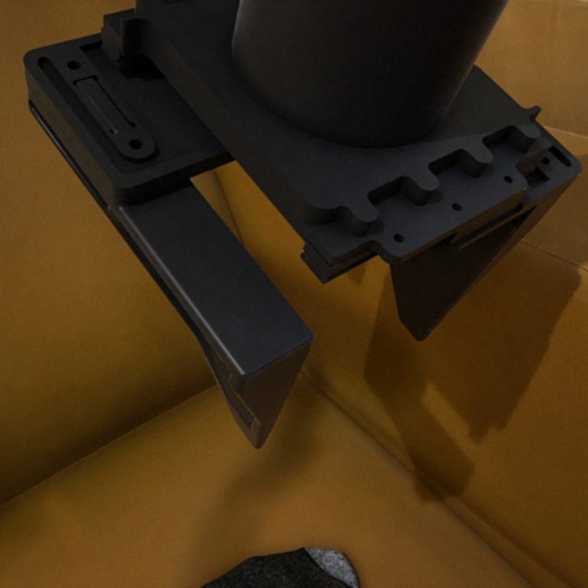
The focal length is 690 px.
camera-to-spot at pixel (226, 573) distance (inches): 18.9
the spot at pixel (99, 411) depth from viewpoint (inches): 24.8
the spot at pixel (233, 138) farther than the spot at pixel (396, 1) by (inches): 1.2
camera depth of the spot at pixel (380, 277) (inches): 17.6
the spot at pixel (455, 5) camera depth (inches): 5.1
the spot at pixel (584, 217) distance from viewpoint (inches): 12.7
